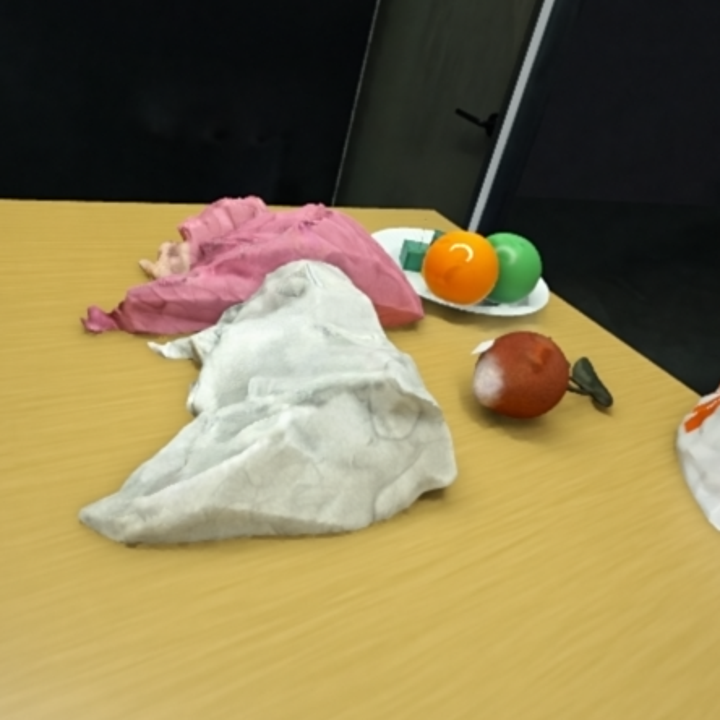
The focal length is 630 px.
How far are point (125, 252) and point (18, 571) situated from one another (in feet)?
1.21

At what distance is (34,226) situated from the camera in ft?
2.10

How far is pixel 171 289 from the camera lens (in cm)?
52.2

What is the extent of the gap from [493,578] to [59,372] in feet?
1.07

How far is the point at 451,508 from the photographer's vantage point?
43.3 cm

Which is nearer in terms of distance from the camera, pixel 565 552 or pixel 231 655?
pixel 231 655

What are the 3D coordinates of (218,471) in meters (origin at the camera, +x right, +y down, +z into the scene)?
(-0.077, 0.060, 0.364)

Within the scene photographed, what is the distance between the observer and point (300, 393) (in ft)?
1.38

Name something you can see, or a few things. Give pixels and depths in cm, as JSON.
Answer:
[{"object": "white cloth", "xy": [302, 411], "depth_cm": 39.7}, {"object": "pink cloth", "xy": [179, 302], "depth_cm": 52.4}, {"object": "orange toy fruit", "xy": [462, 266], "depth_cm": 62.9}, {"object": "round red toy", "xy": [532, 391], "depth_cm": 49.4}]

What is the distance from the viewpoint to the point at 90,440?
16.46 inches

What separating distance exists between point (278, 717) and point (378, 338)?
0.919ft

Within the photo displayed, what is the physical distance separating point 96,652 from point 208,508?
0.08 m

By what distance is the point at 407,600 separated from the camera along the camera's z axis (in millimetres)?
366

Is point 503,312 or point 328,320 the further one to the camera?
point 503,312

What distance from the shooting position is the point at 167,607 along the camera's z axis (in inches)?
13.20

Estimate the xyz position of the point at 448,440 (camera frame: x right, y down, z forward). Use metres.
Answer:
(0.060, 0.053, 0.427)

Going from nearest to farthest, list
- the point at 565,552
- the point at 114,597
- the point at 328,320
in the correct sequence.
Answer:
the point at 114,597 → the point at 565,552 → the point at 328,320

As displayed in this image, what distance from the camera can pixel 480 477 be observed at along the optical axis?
0.47 m
